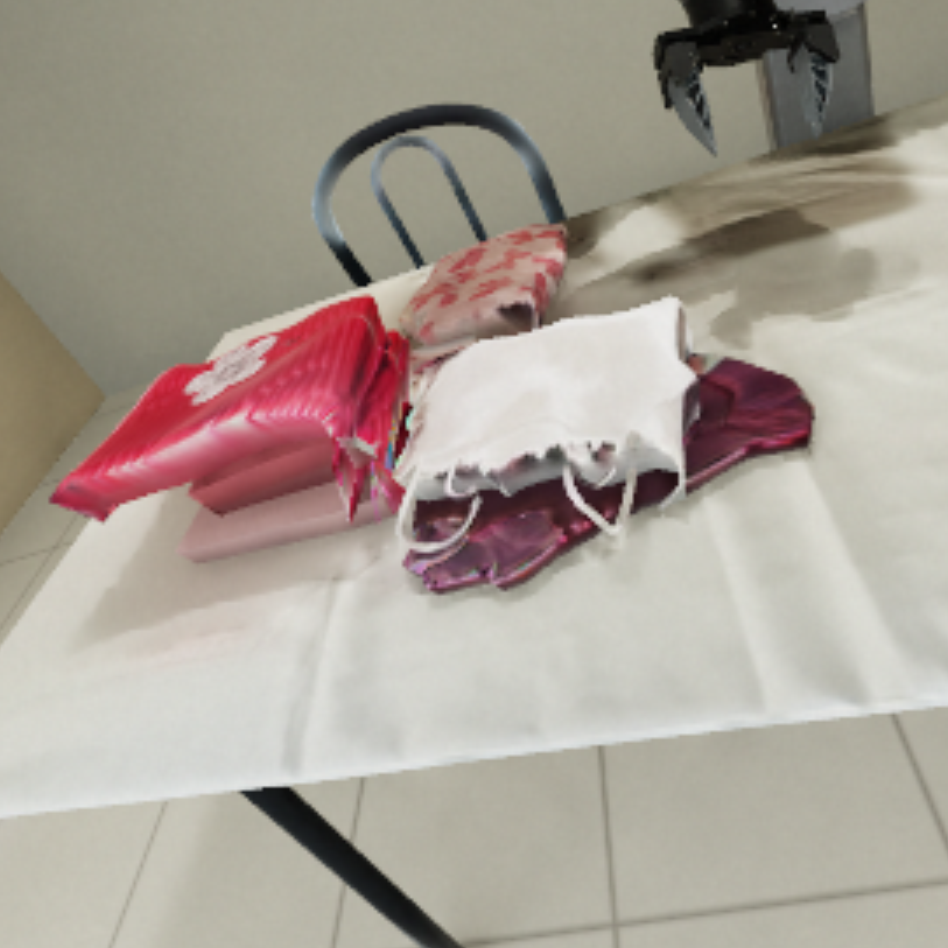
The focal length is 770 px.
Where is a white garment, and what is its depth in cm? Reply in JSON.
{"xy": [529, 432], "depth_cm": 58.1}
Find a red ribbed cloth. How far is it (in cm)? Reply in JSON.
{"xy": [316, 428], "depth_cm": 62.3}
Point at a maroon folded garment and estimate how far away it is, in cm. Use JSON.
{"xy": [547, 522], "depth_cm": 55.9}
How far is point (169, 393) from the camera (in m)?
0.734
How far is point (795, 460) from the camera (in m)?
0.543
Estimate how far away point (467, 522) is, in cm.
57.8
